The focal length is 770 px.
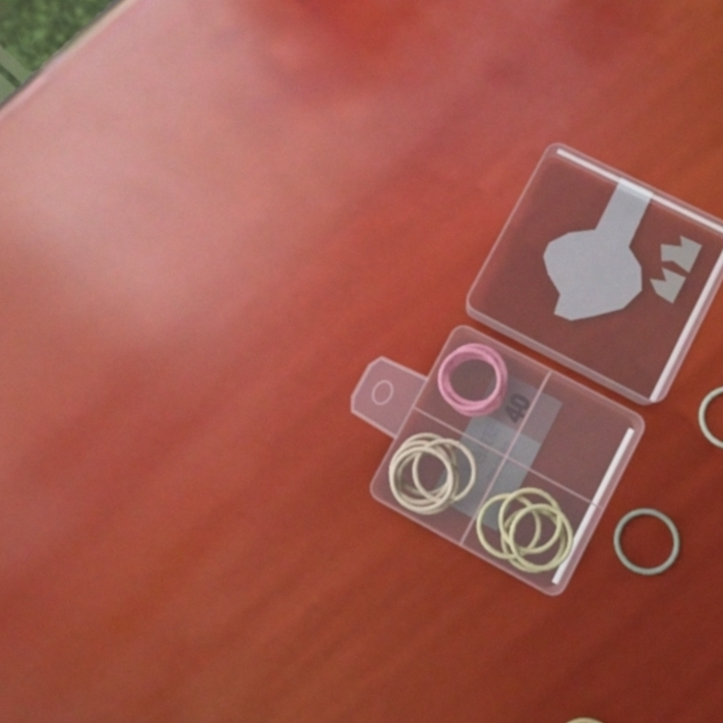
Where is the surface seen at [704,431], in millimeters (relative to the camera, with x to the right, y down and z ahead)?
(111, 23, 245)

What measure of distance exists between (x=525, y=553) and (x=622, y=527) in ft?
0.11

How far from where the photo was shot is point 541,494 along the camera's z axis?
9.54 inches

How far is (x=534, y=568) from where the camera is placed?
0.778 feet

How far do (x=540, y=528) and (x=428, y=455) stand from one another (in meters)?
0.04

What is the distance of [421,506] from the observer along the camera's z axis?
9.54 inches

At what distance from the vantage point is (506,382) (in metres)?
0.25

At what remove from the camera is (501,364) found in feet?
0.81

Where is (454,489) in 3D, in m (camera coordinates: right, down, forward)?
(0.030, 0.041, 0.247)

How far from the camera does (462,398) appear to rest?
0.810ft

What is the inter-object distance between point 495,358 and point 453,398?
19mm

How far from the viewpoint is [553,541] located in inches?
9.45

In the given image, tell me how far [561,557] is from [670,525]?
0.04 m

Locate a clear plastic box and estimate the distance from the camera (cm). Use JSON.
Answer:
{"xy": [603, 285], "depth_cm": 25.3}

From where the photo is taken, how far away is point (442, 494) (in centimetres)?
24.5
